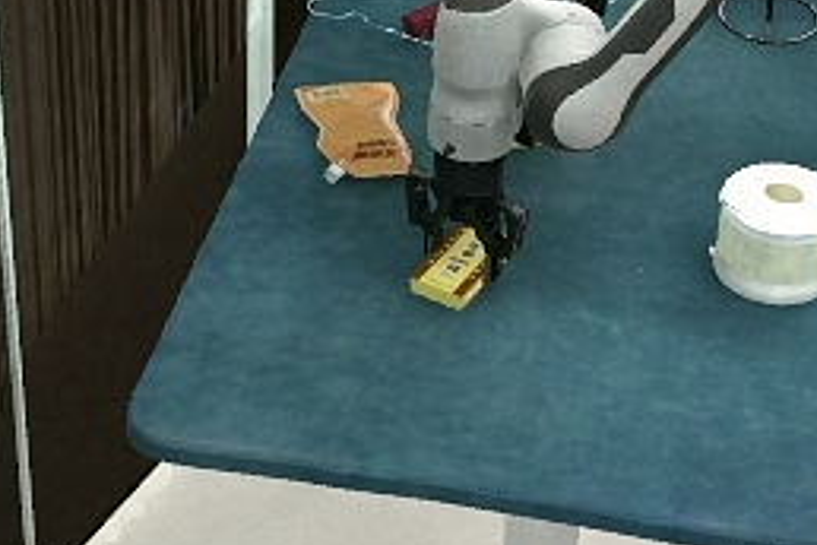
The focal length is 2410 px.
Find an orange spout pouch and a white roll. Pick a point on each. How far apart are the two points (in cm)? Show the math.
Orange spout pouch: pixel (368, 109), depth ≈ 277.2 cm
White roll: pixel (796, 251), depth ≈ 253.0 cm
Offset in the image plane ≈ 49.2 cm
Depth offset = 277.2 - 253.0 = 24.2 cm
Distance = sqrt(offset in the image plane^2 + depth offset^2) = sqrt(49.2^2 + 24.2^2) = 54.8 cm
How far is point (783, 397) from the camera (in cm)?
244.0
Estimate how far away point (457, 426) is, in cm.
237.2
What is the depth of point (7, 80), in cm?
267.5
